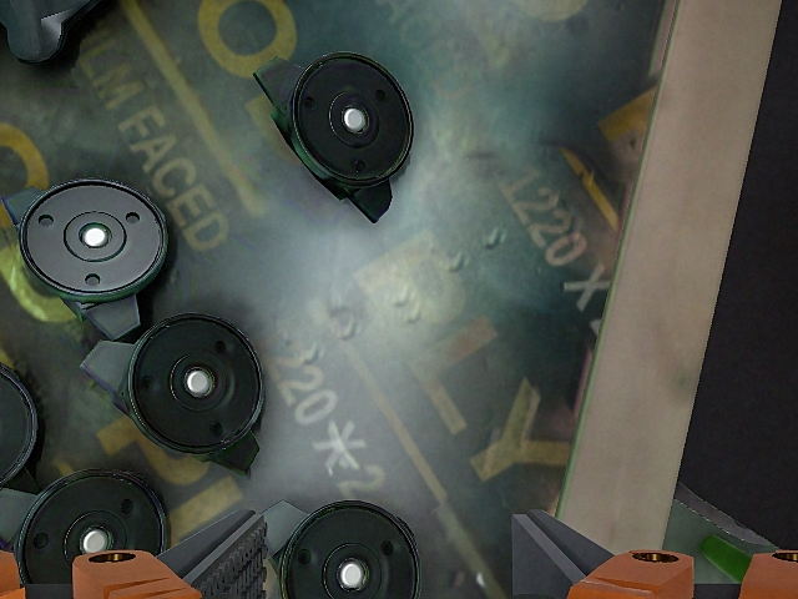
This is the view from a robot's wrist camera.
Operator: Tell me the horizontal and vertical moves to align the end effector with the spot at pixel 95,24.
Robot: 104 millimetres to the left, 163 millimetres up
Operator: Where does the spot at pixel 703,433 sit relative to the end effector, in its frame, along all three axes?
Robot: 222 millimetres to the right, 4 millimetres up, 391 millimetres forward
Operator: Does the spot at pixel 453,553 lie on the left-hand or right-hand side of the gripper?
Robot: Right
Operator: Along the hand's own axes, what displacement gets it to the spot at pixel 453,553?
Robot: 19 millimetres to the right, 15 millimetres down, 76 millimetres forward
